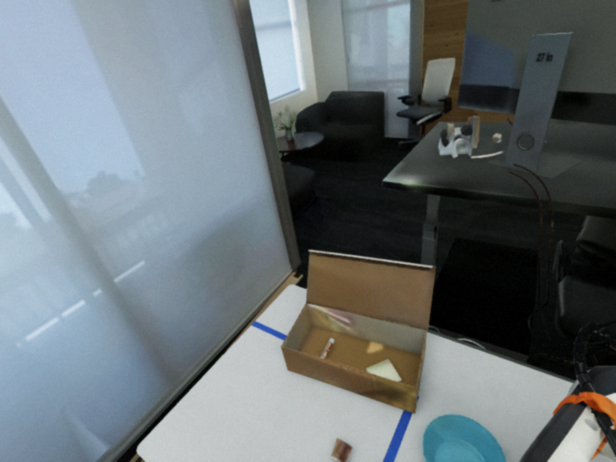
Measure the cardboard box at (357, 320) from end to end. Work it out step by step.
Actual size ≈ 40.0 cm
Edge pixels: (346, 389), (368, 256)
Size in the image = √((368 - 346)² + (389 - 256)²) = 135 px
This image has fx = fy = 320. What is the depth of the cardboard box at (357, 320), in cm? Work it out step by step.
Distance from the camera = focal length · actual size / size in the image = 320 · 40.0 / 135 = 94.8 cm
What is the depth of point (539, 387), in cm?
89.6
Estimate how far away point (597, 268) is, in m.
1.492
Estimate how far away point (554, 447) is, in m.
0.285
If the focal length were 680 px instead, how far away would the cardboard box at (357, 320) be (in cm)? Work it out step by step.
Distance from the camera = focal length · actual size / size in the image = 680 · 40.0 / 135 = 201.5 cm
